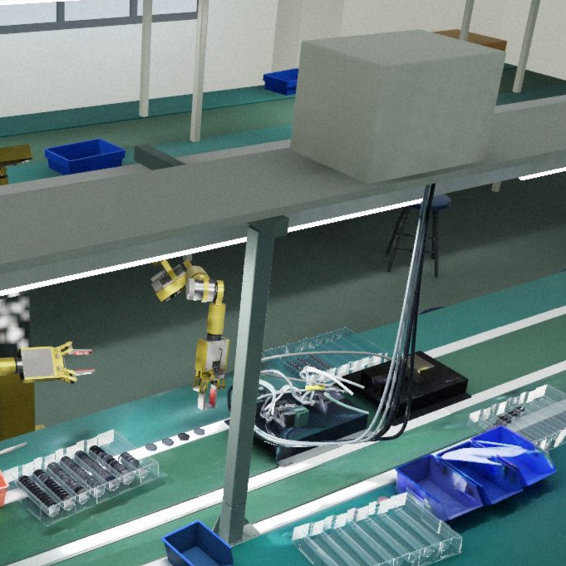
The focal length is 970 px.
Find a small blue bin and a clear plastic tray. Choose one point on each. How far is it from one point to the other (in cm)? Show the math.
Small blue bin: pixel (194, 543), depth ~ 248.2 cm
Clear plastic tray: pixel (71, 507), depth ~ 257.0 cm
Offset in the image plane ~ 32.8 cm
Depth offset = 257.0 - 248.2 = 8.8 cm
Straight-line distance = sqrt(offset in the image plane**2 + depth offset**2) = sqrt(32.8**2 + 8.8**2) = 34.0 cm
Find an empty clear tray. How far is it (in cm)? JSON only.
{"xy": [423, 538], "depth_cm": 252.6}
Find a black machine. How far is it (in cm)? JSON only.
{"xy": [288, 430], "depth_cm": 288.0}
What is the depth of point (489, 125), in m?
2.365
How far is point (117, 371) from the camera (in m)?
4.715
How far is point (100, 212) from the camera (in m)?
1.996
